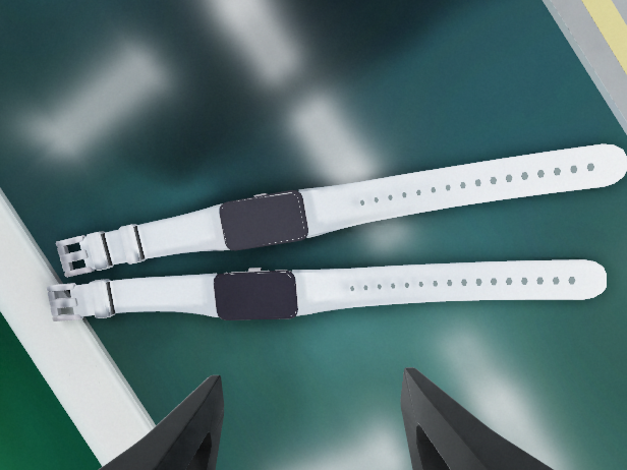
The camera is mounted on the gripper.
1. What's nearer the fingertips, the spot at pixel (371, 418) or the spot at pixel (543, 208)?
The spot at pixel (371, 418)
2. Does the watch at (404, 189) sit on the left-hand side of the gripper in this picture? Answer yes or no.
No
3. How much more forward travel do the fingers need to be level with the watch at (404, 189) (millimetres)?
Around 77 millimeters
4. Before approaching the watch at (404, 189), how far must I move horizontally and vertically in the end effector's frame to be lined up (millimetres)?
Right: 42 millimeters, up: 40 millimeters
